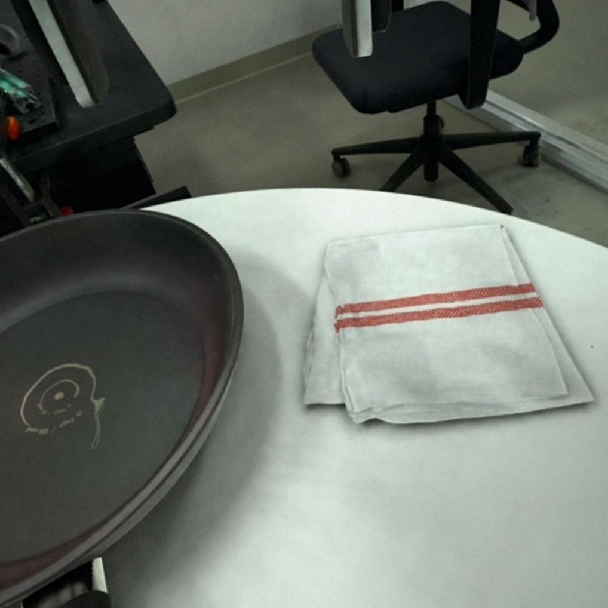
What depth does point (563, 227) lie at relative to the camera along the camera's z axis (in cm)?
142.8

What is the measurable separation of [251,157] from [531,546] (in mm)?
1959

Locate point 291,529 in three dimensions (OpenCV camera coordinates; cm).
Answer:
(-0.7, 12.4, 27.1)

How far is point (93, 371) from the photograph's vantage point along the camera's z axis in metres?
0.373

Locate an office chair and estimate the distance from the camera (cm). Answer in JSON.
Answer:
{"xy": [441, 63], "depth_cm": 119.2}

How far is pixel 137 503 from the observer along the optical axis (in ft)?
0.770

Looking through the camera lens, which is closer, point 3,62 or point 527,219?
point 3,62

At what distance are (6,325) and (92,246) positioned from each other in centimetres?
10.0

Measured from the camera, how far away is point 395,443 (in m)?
0.293

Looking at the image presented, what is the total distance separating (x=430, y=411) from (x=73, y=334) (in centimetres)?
29.1

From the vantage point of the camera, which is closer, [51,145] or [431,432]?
[431,432]

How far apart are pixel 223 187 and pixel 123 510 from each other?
1.787 m

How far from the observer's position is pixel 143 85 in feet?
2.047

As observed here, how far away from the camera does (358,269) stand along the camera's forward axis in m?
0.392

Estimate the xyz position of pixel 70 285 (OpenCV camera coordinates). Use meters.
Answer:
(-0.211, -0.016, 0.442)

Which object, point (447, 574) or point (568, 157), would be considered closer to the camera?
point (447, 574)

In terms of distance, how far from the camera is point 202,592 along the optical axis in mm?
257

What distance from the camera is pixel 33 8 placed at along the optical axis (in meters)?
0.140
